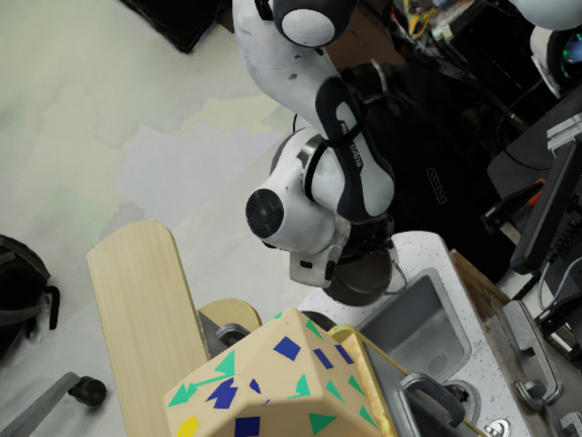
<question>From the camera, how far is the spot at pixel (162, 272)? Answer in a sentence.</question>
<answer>It's roughly 3.40 meters from the lens.</answer>
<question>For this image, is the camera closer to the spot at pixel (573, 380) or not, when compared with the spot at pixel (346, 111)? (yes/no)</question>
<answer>No.</answer>
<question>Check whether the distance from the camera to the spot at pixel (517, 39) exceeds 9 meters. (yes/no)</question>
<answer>No.</answer>
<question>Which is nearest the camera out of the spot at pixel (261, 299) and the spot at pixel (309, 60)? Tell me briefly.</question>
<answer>the spot at pixel (309, 60)</answer>
